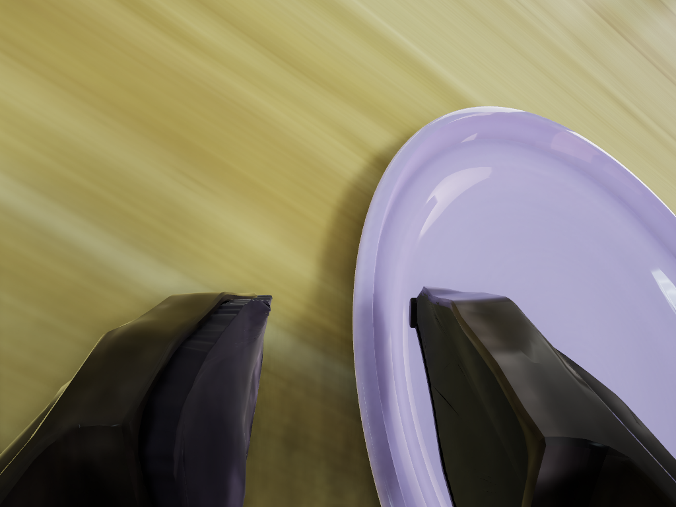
Measured from the camera, pixel (104, 446) is 33mm away.
Measured from the camera, pixel (122, 151) is 101mm away.
Measured from the camera, pixel (429, 213) is 133mm away.
Measured from the camera, pixel (602, 214) is 182mm away.
